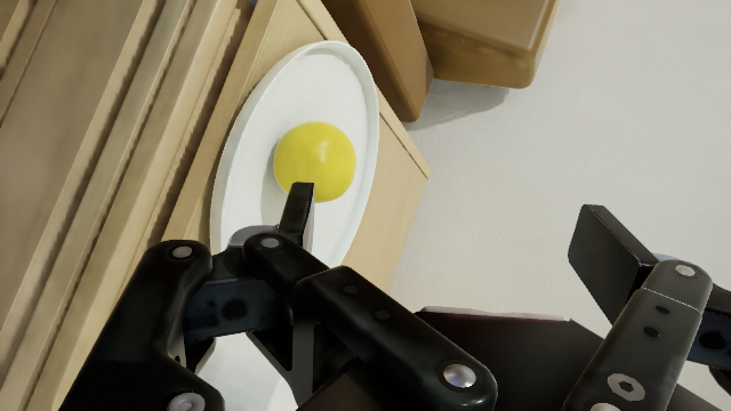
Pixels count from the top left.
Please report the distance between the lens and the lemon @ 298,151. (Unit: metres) 0.38 m.
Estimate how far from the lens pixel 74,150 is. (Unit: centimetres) 37 cm.
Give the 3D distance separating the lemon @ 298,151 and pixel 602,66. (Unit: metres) 0.70 m.
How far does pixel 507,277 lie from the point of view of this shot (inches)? 33 in.
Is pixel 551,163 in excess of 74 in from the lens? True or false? False.
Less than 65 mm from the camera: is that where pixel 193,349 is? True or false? False.
